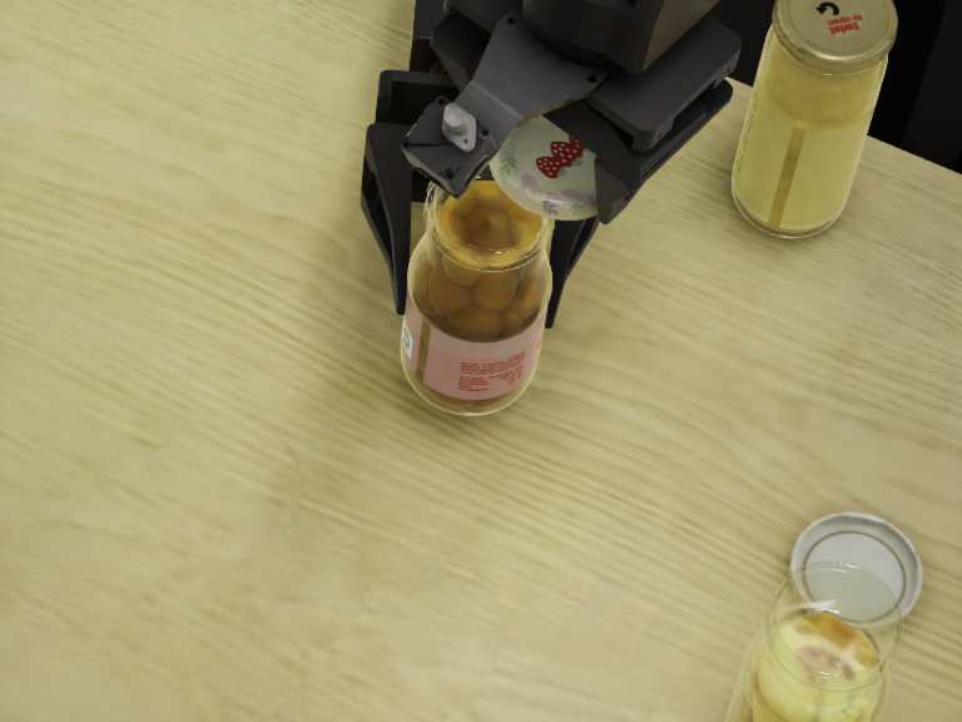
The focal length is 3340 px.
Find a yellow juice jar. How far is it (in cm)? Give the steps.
Location: (784, 184)
Edges: (744, 122), (860, 152)
Span in pixels = √((860 − 744)² + (152 − 122)²) = 120 px
Real span ≈ 5.6 cm
Depth = focal length × real span / span in pixels = 3340 × 5.6 / 120 = 155.9 cm
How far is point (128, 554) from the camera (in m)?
1.47
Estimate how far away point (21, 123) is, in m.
1.59
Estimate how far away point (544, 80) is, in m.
1.27
